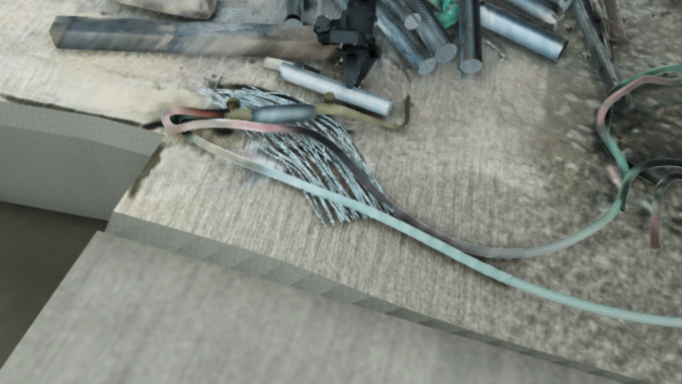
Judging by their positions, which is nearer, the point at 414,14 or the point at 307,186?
the point at 307,186

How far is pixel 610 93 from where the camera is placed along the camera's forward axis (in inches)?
42.42

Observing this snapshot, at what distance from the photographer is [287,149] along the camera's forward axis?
98.7cm

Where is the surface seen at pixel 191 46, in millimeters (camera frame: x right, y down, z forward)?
(-304, -297, 1132)

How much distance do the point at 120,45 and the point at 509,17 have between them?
0.827 meters

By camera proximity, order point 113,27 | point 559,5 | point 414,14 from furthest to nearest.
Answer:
1. point 559,5
2. point 414,14
3. point 113,27

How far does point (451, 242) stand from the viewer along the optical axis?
2.887ft

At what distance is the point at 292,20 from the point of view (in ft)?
4.057

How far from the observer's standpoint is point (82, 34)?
1110mm

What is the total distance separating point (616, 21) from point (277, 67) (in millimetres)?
806

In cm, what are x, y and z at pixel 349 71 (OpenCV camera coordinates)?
(1.6, -22.7, 103.9)

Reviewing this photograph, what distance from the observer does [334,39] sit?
3.212 feet

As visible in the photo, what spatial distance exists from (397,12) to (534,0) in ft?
1.089

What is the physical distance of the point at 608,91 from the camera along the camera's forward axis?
1.120 metres

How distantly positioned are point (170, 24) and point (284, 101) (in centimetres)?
30.7

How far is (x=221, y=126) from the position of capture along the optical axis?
983mm

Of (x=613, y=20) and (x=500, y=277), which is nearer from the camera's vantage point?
(x=500, y=277)

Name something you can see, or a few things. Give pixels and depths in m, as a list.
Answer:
- plain silver metal tube [494, 15]: 1.219 m
- long thin rusty bar [602, 16]: 1.247 m
- hose [229, 157]: 0.968 m
- long rectangular bar [203, 34]: 1.124 m
- perforated tube [351, 95]: 1.059 m
